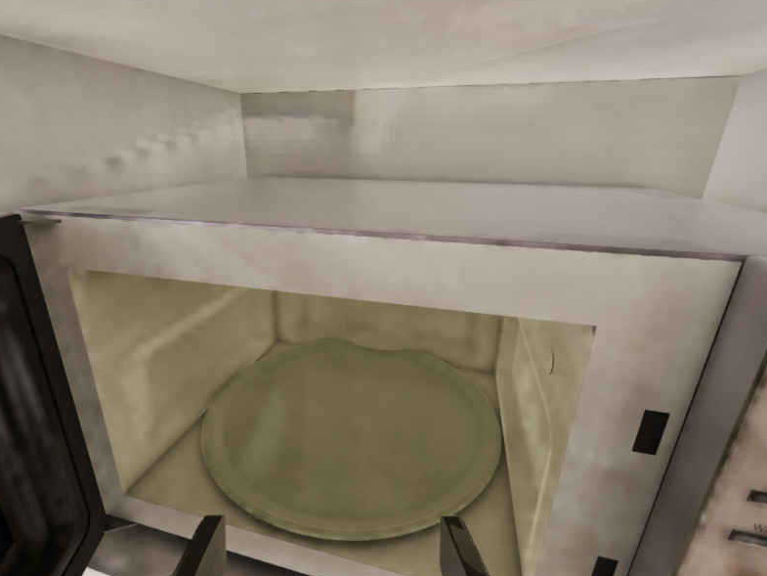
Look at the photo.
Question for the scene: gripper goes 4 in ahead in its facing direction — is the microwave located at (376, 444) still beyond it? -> Yes
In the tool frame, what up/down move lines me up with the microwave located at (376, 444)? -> 2.8 in down
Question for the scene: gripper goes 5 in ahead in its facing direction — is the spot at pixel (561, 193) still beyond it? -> Yes
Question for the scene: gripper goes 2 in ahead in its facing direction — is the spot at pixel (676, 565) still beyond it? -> No
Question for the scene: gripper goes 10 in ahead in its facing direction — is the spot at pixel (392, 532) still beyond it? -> No
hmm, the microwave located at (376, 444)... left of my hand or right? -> right
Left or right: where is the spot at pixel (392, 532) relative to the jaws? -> right
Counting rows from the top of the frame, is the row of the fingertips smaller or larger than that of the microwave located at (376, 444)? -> Larger
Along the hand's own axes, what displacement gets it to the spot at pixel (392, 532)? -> 1.4 in right; 3.6 in down; 4.7 in forward
